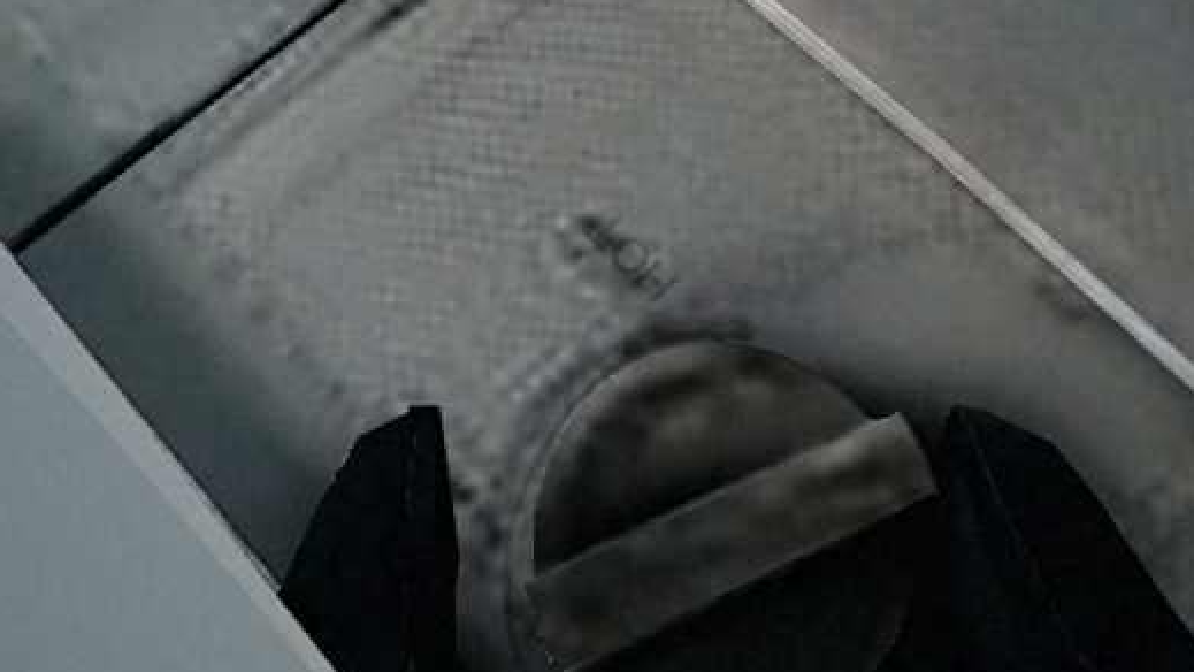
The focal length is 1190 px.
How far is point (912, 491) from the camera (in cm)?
11.7
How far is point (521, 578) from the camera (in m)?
0.14
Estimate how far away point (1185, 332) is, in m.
0.14
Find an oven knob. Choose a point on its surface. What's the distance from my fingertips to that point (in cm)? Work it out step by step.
Where the fingertips would meet: at (689, 477), depth ≈ 12.8 cm
Oven knob: at (702, 574), depth ≈ 11.5 cm
Forward = object depth − fingertip depth = 11.5 − 12.8 = -1.3 cm
Right of the fingertips ≈ 0.0 cm
Down from the fingertips ≈ 0.6 cm
Total distance = √(forward² + right² + down²) = √((-1.3)² + 0.0² + 0.6²) = 1.4 cm
